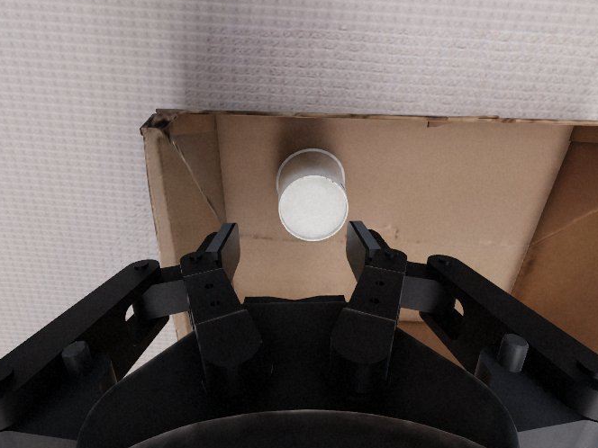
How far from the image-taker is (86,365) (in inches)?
2.68

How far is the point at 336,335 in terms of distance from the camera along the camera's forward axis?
2.40 inches

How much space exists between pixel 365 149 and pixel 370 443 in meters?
0.28

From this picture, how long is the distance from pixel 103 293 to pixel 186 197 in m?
0.14

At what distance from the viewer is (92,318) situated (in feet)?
0.25

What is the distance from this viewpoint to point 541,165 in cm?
28.5

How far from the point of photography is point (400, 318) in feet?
1.17

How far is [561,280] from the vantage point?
280 millimetres

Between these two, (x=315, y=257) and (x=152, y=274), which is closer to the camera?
(x=152, y=274)

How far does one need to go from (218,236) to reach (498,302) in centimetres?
10.7

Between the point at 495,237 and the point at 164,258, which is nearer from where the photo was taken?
the point at 164,258

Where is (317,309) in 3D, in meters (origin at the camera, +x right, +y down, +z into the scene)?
(0.005, 0.024, 0.082)

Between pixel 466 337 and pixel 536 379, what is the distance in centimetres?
2.2

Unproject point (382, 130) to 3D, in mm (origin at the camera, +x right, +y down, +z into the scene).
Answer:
(80, -90, 273)

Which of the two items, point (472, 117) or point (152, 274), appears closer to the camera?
point (152, 274)

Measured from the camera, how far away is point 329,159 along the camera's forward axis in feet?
0.86

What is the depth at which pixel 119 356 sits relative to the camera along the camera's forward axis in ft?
0.28
